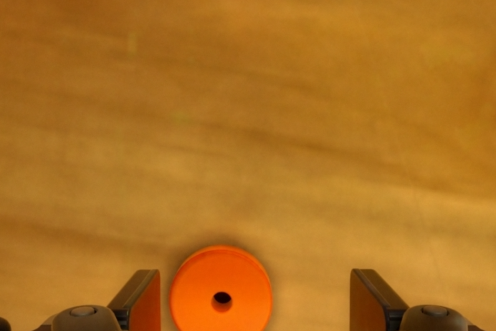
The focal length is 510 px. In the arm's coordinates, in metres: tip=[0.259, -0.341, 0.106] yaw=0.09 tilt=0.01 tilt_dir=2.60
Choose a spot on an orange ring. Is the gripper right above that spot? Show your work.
Orange ring: at (249, 315)
Where the gripper would land: (254, 273)
Gap right in the image ≈ -0.002 m
Gap up in the image ≈ -0.015 m
Image right, in the arm's axes = (cos(yaw), sin(yaw)) = (cos(0.09), sin(0.09)) = (0.996, 0.090)
Image up, in the arm's axes = (-sin(yaw), cos(yaw)) = (-0.090, 0.996)
Move = gap right * image right + gap up * image up = -0.002 * (0.996, 0.090) + (-0.015) * (-0.090, 0.996) = (-0.001, -0.015) m
Goal = tip + move = (0.259, -0.341) + (-0.001, -0.015) = (0.258, -0.356) m
Length of the move = sqrt((-0.001)^2 + (-0.015)^2) = 0.015 m
Lined up (within 0.02 m)? 0.015 < 0.02, so yes
